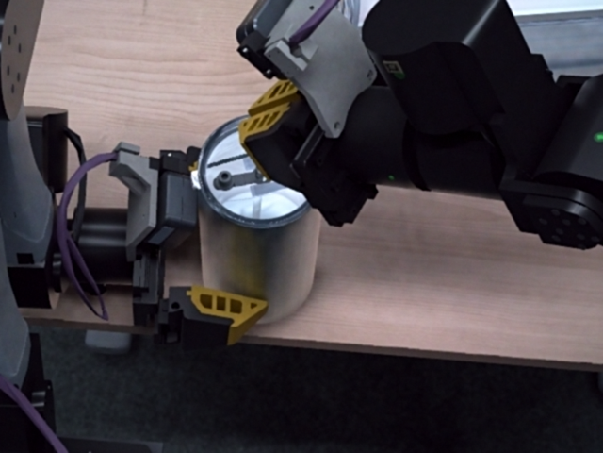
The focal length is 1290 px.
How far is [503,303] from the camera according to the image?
3.298ft

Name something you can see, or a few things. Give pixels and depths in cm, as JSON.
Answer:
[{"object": "silver steel tumbler", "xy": [280, 251], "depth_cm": 88.1}]

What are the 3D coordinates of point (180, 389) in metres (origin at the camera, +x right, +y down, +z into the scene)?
(-0.155, 0.208, 1.657)

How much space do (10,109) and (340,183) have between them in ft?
0.636

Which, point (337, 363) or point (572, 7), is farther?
point (337, 363)

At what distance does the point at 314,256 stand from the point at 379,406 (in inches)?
29.48

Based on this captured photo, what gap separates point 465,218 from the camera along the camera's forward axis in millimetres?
1038

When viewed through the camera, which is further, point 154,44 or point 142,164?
point 154,44

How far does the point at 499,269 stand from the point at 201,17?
0.338m

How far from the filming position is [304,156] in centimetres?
71.9

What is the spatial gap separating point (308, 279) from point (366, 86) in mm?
257

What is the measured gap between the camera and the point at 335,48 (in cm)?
72.0

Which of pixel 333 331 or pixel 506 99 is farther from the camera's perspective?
pixel 333 331

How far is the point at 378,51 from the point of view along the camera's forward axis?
2.085 feet

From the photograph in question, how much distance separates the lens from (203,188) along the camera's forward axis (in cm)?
85.2

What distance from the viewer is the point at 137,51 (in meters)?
1.098

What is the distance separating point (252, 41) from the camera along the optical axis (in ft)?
2.297

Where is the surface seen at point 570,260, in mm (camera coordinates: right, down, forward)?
(213, 26, 1025)
